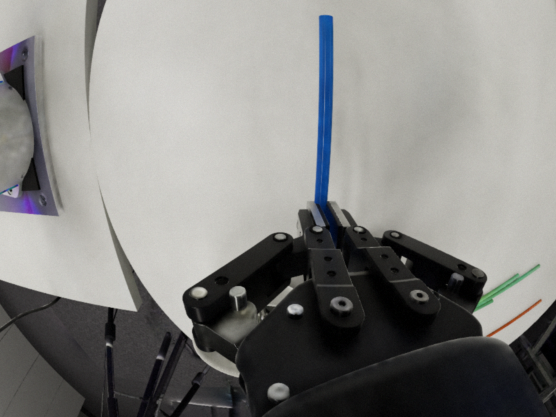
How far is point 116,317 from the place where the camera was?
4.528 ft

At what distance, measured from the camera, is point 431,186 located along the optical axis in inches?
11.11

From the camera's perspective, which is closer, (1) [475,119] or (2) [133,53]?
(2) [133,53]

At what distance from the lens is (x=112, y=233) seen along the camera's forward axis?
301 mm

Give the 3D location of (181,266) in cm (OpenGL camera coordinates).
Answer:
(-12.4, -7.5, -31.7)

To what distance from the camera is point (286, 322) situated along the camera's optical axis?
7.4cm

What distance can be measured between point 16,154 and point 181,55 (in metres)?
0.240

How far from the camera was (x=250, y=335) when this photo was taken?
0.070m

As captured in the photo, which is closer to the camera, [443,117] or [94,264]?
[443,117]

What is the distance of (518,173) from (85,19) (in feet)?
1.993

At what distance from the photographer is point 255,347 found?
65 millimetres

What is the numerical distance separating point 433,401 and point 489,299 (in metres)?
0.540

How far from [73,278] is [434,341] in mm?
474

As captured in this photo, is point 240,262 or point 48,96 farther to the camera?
point 48,96

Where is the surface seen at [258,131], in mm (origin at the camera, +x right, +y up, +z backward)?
(-19, 76, -252)

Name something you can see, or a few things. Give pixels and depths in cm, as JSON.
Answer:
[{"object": "blue straw", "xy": [324, 94], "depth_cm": 13.4}]

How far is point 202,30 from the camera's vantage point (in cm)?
20.7

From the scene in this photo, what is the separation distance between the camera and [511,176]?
0.917 ft
